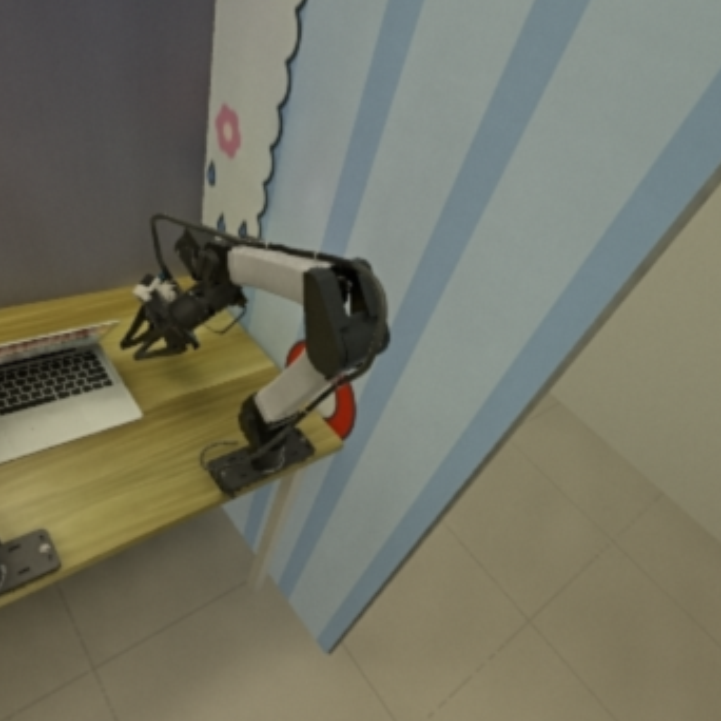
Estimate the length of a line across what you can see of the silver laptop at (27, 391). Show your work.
True span ≈ 18.2 cm
Edge pixels: (12, 341), (45, 451)
Apparent span = √((45 − 12)² + (451 − 341)²) = 115 px
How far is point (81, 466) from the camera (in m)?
0.84
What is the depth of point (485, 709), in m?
1.49
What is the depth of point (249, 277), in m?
0.71
